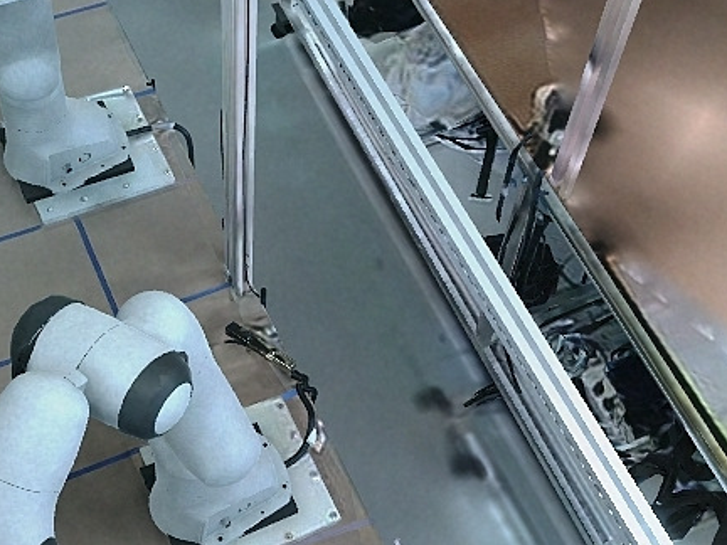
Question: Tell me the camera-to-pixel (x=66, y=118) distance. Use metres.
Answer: 2.37

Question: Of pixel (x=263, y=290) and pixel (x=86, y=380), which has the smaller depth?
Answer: pixel (x=86, y=380)

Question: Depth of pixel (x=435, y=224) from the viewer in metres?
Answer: 1.37

